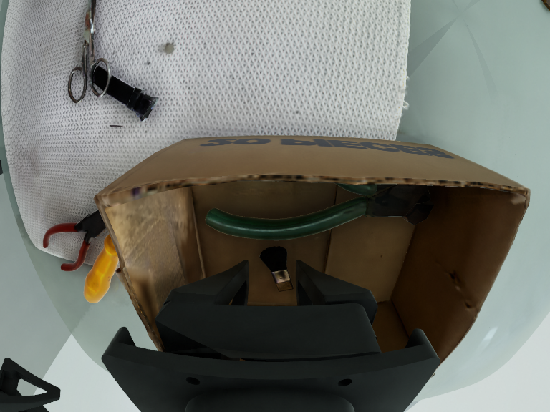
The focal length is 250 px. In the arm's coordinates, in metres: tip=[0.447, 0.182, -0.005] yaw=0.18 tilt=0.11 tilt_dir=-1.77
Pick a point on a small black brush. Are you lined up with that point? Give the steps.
Small black brush: at (275, 259)
Going straight down, the gripper lands at: (273, 258)
Error right in the picture ~ 0.002 m
Error up in the picture ~ 0.000 m
Picture right, in the arm's axes = (cos(yaw), sin(yaw)) = (cos(0.18), sin(0.18)) = (0.984, 0.179)
Picture up, in the arm's axes = (-sin(yaw), cos(yaw)) = (-0.179, 0.984)
Move = error right * picture right + error up * picture up = 0.002 * (0.984, 0.179) + 0.000 * (-0.179, 0.984) = (0.002, 0.000) m
Goal = tip + move = (0.447, 0.182) + (0.002, 0.000) = (0.449, 0.182) m
Length of the move = sqrt(0.002**2 + 0.000**2) = 0.002 m
Lined up (within 0.02 m)? 0.002 < 0.02, so yes
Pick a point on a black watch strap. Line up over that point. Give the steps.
Black watch strap: at (134, 99)
Going straight down, the gripper lands at: (273, 258)
Error right in the picture ~ -0.086 m
Error up in the picture ~ 0.110 m
Picture right, in the arm's axes = (cos(yaw), sin(yaw)) = (cos(0.18), sin(0.18)) = (0.984, 0.179)
Picture up, in the arm's axes = (-sin(yaw), cos(yaw)) = (-0.179, 0.984)
Move = error right * picture right + error up * picture up = -0.086 * (0.984, 0.179) + 0.110 * (-0.179, 0.984) = (-0.104, 0.093) m
Goal = tip + move = (0.447, 0.182) + (-0.104, 0.093) = (0.343, 0.275) m
Length of the move = sqrt((-0.104)**2 + 0.093**2) = 0.140 m
Lined up before moving (within 0.02 m)? 0.140 >= 0.02, so no
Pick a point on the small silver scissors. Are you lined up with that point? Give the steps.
Small silver scissors: at (91, 15)
Going straight down, the gripper lands at: (273, 258)
Error right in the picture ~ -0.127 m
Error up in the picture ~ 0.182 m
Picture right, in the arm's axes = (cos(yaw), sin(yaw)) = (cos(0.18), sin(0.18)) = (0.984, 0.179)
Picture up, in the arm's axes = (-sin(yaw), cos(yaw)) = (-0.179, 0.984)
Move = error right * picture right + error up * picture up = -0.127 * (0.984, 0.179) + 0.182 * (-0.179, 0.984) = (-0.158, 0.156) m
Goal = tip + move = (0.447, 0.182) + (-0.158, 0.156) = (0.289, 0.338) m
Length of the move = sqrt((-0.158)**2 + 0.156**2) = 0.222 m
Lined up (within 0.02 m)? 0.222 >= 0.02, so no
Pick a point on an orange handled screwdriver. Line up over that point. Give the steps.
Orange handled screwdriver: at (94, 285)
Going straight down, the gripper lands at: (273, 258)
Error right in the picture ~ -0.162 m
Error up in the picture ~ -0.036 m
Picture right, in the arm's axes = (cos(yaw), sin(yaw)) = (cos(0.18), sin(0.18)) = (0.984, 0.179)
Picture up, in the arm's axes = (-sin(yaw), cos(yaw)) = (-0.179, 0.984)
Move = error right * picture right + error up * picture up = -0.162 * (0.984, 0.179) + (-0.036) * (-0.179, 0.984) = (-0.153, -0.064) m
Goal = tip + move = (0.447, 0.182) + (-0.153, -0.064) = (0.294, 0.118) m
Length of the move = sqrt((-0.153)**2 + (-0.064)**2) = 0.166 m
Lined up before moving (within 0.02 m)? 0.166 >= 0.02, so no
